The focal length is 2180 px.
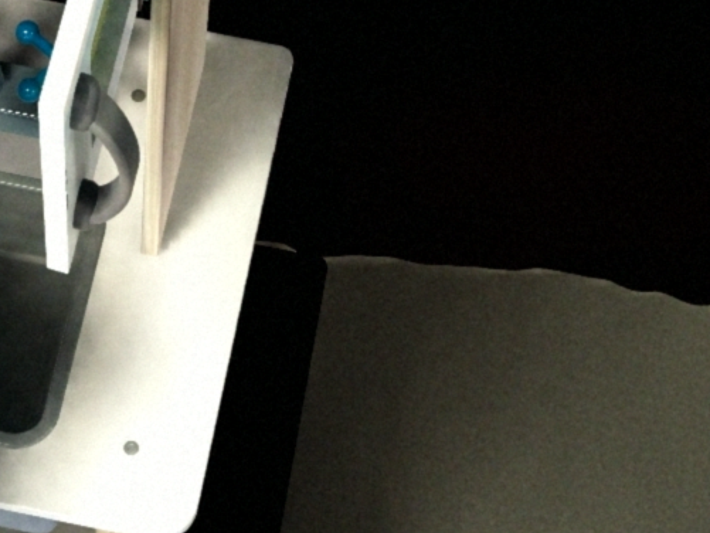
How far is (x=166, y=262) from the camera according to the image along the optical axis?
44.48 inches

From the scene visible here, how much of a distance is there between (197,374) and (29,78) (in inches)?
6.80

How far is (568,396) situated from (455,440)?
0.114 metres

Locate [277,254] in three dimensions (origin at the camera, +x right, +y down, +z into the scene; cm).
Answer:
(-5.5, -0.9, 155.2)

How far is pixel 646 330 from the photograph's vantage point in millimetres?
2034

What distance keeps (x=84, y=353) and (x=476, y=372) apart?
36.62 inches

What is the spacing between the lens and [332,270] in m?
2.028

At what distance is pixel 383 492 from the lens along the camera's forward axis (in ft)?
6.361

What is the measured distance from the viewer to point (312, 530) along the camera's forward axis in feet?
6.289

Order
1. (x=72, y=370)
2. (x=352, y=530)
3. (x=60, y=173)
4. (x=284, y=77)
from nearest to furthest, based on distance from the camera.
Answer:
(x=60, y=173)
(x=72, y=370)
(x=284, y=77)
(x=352, y=530)

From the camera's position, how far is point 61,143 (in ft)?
2.456

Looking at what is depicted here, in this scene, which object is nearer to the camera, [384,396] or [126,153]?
[126,153]

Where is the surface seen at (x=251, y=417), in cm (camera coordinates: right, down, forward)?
(-7.1, 10.3, 149.7)

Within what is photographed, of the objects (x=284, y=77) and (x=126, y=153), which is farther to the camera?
(x=284, y=77)

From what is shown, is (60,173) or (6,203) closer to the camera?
(60,173)

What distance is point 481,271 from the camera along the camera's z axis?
2.043 m

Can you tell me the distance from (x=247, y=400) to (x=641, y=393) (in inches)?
23.81

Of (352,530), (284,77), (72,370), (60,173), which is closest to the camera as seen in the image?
(60,173)

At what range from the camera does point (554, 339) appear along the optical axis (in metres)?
2.020

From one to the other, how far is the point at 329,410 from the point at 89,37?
1228 millimetres

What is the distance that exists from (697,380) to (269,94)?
93.2 centimetres

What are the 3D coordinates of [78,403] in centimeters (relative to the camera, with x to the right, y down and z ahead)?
(-13.9, 6.9, 109.1)

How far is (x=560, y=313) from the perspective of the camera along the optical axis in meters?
2.032
